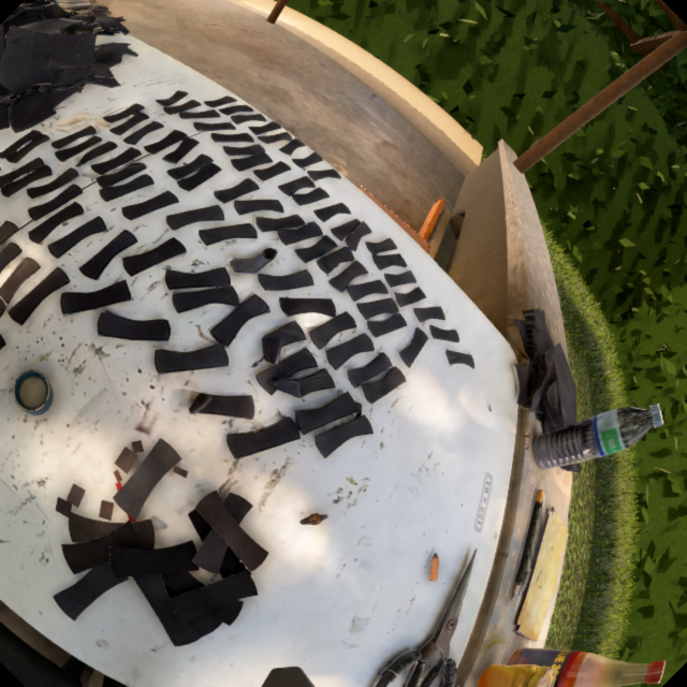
What distance separates the black strip at (253, 306) from the camera? (in cm)
Roughly 28 cm.
What distance separates the black scrap at (186, 584) from the camera? (in cm)
Roughly 15 cm.
What distance separates the point at (287, 239) from the camera? (in cm)
Roughly 33 cm.
What distance separates the point at (644, 420) from the camera? (in cm)
Roughly 29 cm.
